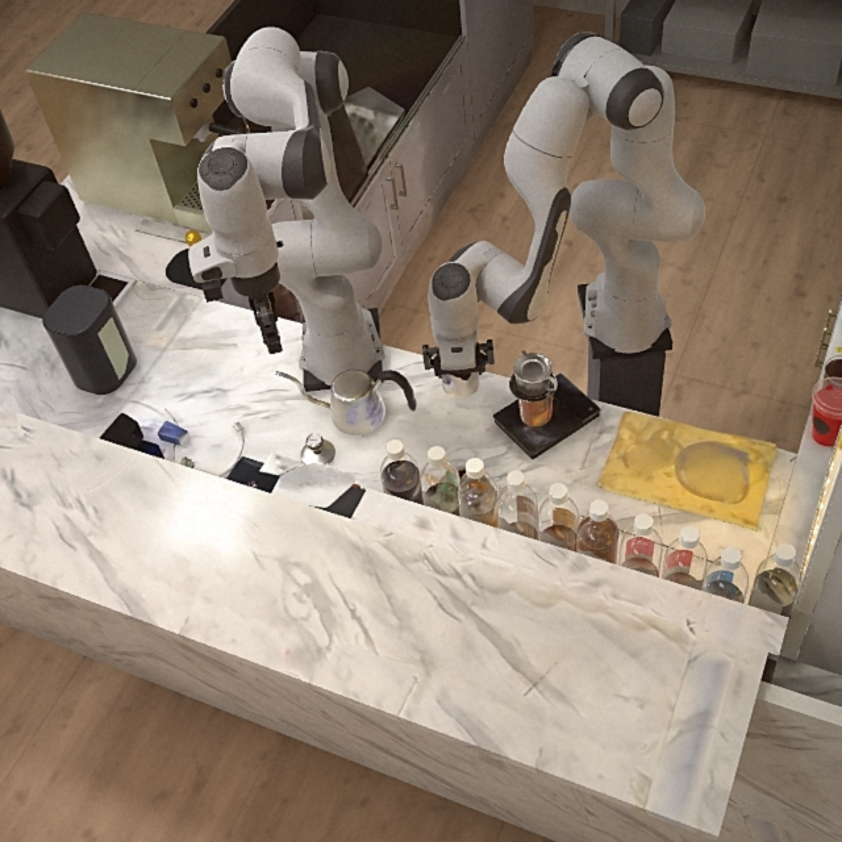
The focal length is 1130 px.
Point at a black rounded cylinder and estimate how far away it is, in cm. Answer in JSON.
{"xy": [103, 346], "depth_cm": 239.6}
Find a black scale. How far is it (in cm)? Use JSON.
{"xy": [567, 401], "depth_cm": 232.4}
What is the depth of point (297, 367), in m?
2.484
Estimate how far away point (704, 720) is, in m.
1.675
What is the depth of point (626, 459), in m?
2.244
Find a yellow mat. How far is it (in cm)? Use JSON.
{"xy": [646, 472], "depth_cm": 222.1}
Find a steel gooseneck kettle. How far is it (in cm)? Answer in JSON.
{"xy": [361, 392], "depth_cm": 228.8}
